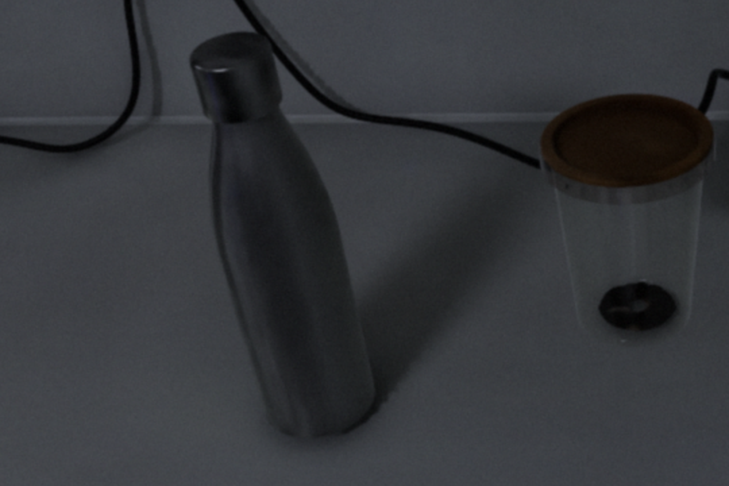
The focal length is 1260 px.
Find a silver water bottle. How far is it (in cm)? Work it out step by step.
Position in the image: (288, 220)
Edges: (228, 289), (346, 259)
Span in pixels = sqrt((346 - 228)**2 + (289 - 259)**2) = 122 px
True span ~ 6.9 cm
Distance = focal length * true span / span in pixels = 1260 * 6.9 / 122 = 71.3 cm
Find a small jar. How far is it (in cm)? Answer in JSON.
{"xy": [652, 272], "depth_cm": 75.1}
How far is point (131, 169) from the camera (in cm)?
107.3
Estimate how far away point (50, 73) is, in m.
1.134
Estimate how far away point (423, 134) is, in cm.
104.7
